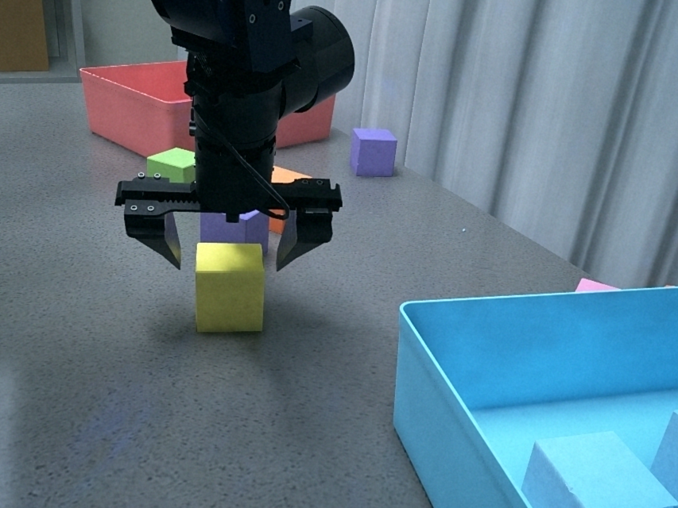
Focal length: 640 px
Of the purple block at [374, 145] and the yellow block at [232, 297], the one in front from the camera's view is the yellow block.
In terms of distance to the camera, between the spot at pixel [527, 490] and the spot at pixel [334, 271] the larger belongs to the spot at pixel [334, 271].
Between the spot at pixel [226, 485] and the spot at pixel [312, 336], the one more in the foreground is the spot at pixel [226, 485].
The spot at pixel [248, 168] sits 40.9 centimetres from the camera.
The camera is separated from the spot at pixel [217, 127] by 41.4 centimetres.
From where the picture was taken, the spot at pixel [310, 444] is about 44.2 centimetres away.
